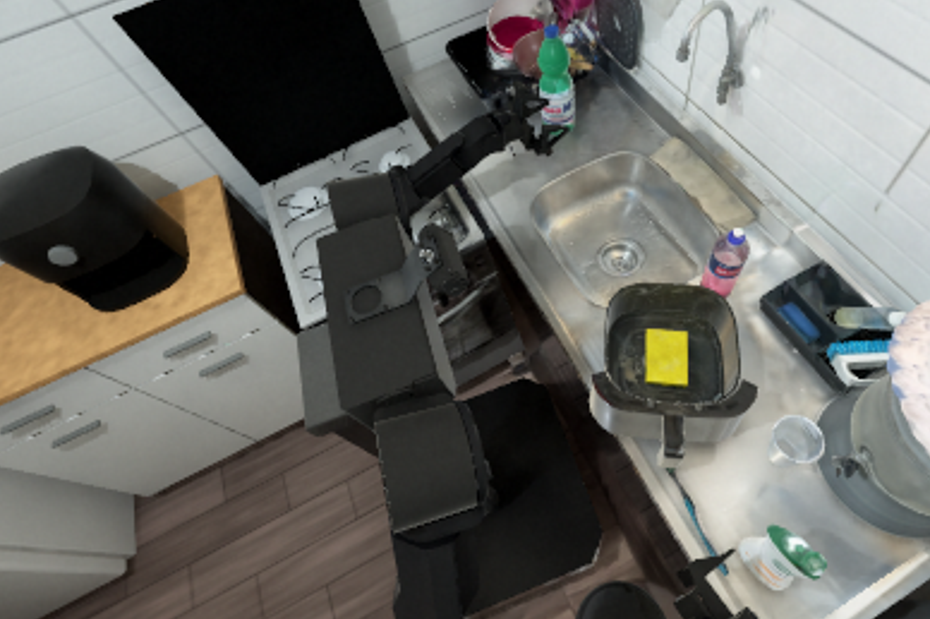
Can you estimate how wide the black air fryer basket located at (660, 305) actually is?
Answer:
~10.2 inches
How far away from the viewer does the dark grey sink caddy located at (816, 281) sit?
Answer:
~41.1 inches
How far from the camera would you say the pink dish soap bottle located at (720, 274) is?
Answer:
~36.7 inches
